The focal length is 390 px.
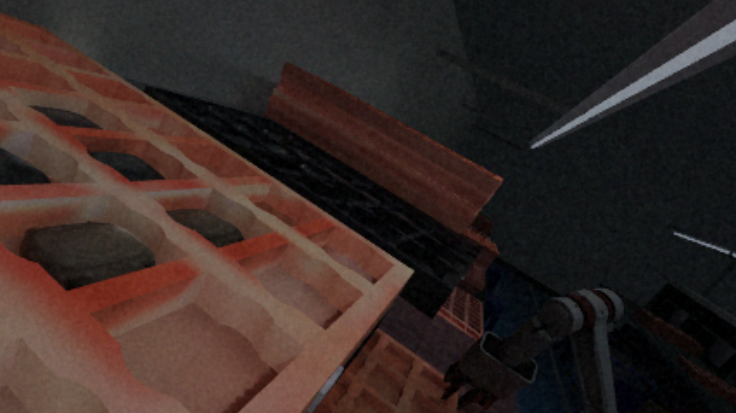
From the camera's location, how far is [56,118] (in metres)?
0.233

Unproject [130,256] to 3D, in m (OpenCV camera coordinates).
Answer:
(-0.100, 0.021, 0.150)

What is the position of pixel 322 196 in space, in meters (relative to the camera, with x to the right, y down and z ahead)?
(-0.070, -0.014, 0.530)

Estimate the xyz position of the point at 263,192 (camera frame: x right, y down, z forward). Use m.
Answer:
(-0.093, -0.012, 0.324)

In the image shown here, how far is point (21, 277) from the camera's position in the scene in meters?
0.110

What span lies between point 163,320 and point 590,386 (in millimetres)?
579

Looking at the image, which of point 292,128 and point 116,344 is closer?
point 116,344

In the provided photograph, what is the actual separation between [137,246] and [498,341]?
601mm

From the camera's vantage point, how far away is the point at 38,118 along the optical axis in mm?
210

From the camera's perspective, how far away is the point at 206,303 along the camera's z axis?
169mm

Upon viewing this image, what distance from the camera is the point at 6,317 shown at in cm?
9.6

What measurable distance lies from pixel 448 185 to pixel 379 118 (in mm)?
185

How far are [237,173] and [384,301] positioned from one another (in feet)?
0.617

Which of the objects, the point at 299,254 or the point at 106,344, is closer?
the point at 106,344

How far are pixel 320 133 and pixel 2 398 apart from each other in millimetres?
757

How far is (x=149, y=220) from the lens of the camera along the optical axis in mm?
180

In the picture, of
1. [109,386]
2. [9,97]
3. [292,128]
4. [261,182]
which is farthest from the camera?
[292,128]

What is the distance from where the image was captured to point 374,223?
1.669 ft

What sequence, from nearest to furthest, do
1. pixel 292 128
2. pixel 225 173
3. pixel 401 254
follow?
pixel 225 173
pixel 401 254
pixel 292 128

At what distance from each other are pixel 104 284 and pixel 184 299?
0.130 feet

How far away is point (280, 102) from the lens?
2.752 feet

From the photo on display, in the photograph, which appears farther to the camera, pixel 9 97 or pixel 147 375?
pixel 9 97

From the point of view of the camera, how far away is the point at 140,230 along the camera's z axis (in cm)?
18.1
